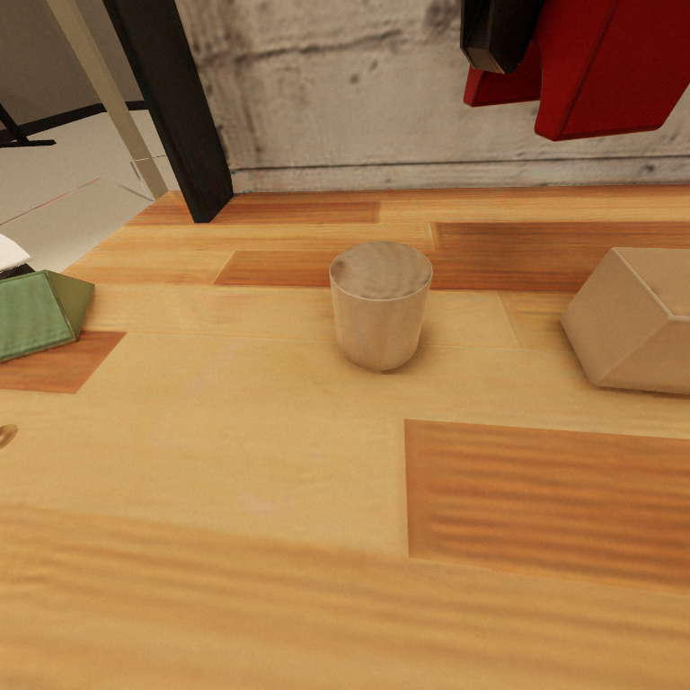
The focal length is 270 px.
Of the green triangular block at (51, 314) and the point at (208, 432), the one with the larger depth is the green triangular block at (51, 314).
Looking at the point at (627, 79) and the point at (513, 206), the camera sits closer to the point at (627, 79).
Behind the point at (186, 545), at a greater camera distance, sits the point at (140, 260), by 8.2 cm.
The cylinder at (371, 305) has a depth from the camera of 6.8 cm.
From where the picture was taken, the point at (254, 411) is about 8.3 cm away.
